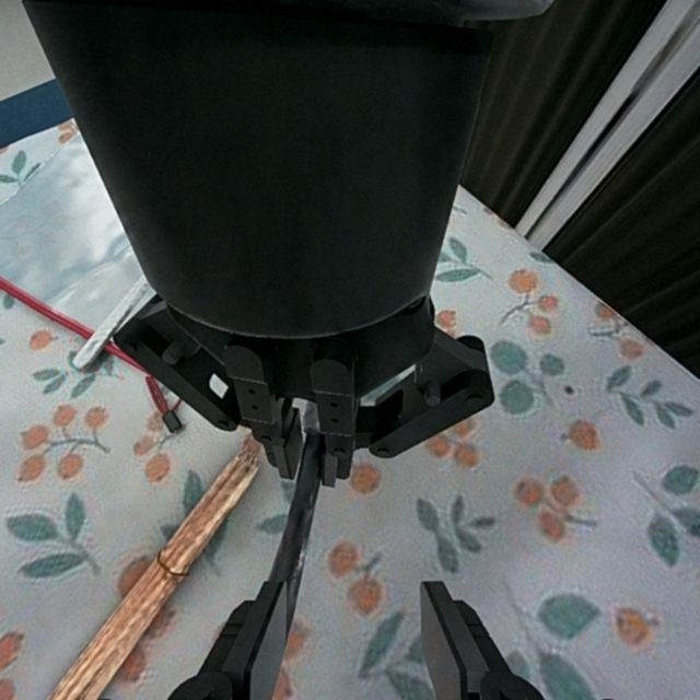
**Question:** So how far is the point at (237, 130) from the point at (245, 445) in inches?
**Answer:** 10.7 inches

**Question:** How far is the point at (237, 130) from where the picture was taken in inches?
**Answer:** 1.5 inches

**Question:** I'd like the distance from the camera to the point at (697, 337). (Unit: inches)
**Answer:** 23.6 inches

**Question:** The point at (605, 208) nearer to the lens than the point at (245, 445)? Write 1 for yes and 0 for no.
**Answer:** 0

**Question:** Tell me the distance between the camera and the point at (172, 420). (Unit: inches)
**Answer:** 10.9 inches

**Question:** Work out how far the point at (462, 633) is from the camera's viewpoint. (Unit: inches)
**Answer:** 3.2 inches

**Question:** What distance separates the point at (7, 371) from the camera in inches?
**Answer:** 11.9 inches

